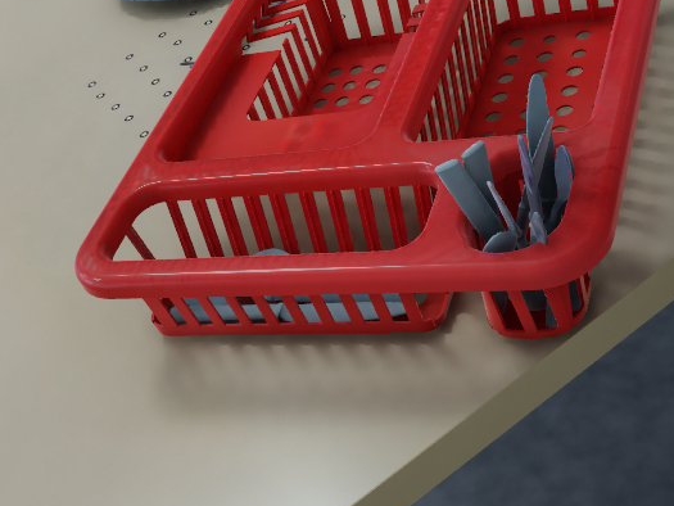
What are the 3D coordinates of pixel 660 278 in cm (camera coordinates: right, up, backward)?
(15.3, -1.2, -58.6)

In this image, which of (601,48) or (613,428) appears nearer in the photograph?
(601,48)

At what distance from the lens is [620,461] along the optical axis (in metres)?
1.422

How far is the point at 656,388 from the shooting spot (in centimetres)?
148.3

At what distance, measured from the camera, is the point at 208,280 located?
1.904 feet

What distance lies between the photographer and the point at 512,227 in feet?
1.769

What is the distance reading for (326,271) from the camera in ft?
1.822

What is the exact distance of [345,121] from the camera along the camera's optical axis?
2.205ft

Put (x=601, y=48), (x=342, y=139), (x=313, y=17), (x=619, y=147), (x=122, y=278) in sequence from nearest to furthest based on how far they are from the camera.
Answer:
(x=619, y=147) → (x=122, y=278) → (x=342, y=139) → (x=601, y=48) → (x=313, y=17)

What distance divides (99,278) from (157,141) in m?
0.109

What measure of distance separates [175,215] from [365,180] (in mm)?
117

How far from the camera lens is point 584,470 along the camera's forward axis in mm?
1429

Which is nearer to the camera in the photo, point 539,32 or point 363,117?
point 363,117

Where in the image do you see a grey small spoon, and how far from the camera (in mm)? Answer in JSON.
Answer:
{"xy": [500, 240], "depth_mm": 528}

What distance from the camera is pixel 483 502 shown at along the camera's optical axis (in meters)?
1.443

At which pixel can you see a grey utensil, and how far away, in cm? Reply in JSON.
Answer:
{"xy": [532, 191], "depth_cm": 53.4}

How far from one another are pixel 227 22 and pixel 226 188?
0.554ft

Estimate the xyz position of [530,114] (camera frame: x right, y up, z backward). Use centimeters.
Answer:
(8.8, 6.3, -56.1)

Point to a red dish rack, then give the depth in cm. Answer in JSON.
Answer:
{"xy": [209, 99], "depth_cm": 72.8}

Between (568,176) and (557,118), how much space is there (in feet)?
0.463
